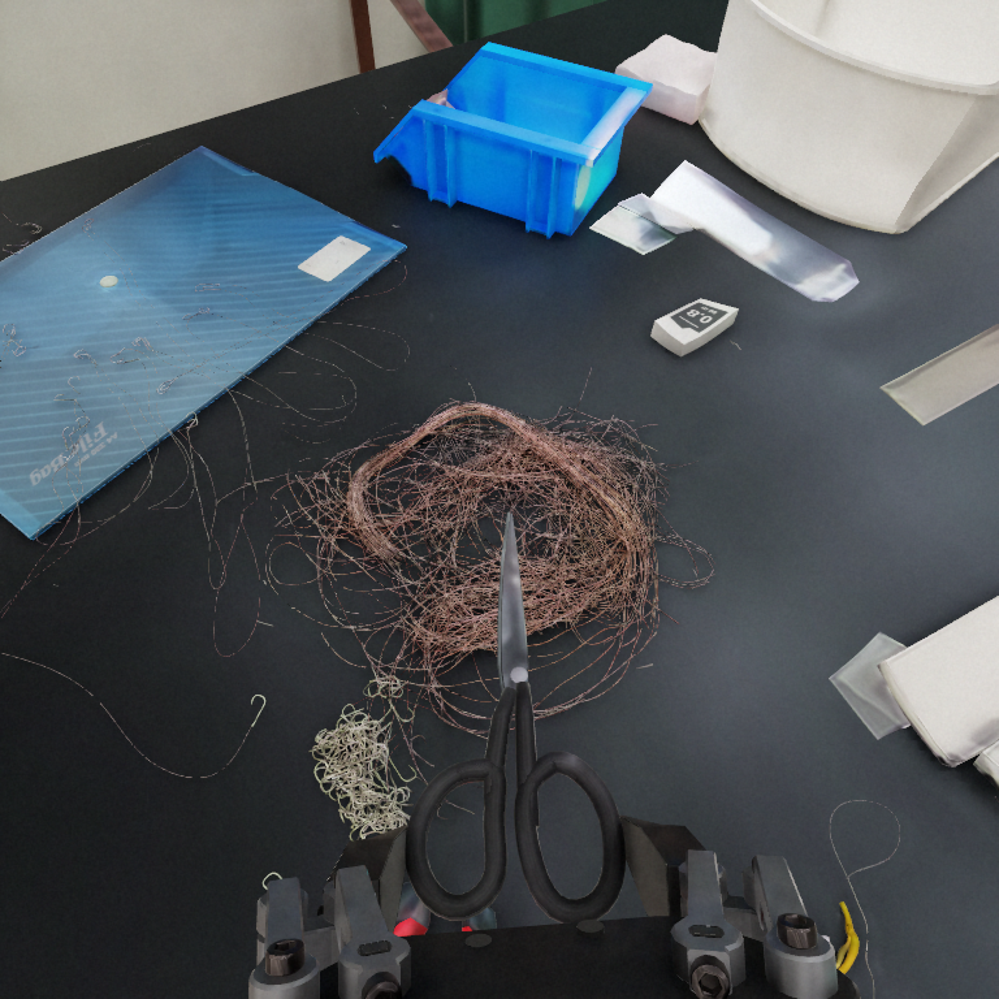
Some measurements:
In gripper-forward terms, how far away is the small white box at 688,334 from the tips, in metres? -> 0.221 metres
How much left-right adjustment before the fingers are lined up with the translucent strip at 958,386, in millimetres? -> right 315 millimetres
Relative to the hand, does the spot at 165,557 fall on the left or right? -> left
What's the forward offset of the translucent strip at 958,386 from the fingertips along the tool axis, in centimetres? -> 21.6 centimetres
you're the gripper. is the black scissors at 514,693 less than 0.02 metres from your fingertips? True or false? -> false
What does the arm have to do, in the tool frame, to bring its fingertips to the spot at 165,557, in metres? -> left 0.187 metres; up 0.094 metres; forward 0.163 metres
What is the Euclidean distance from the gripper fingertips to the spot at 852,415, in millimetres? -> 367 millimetres
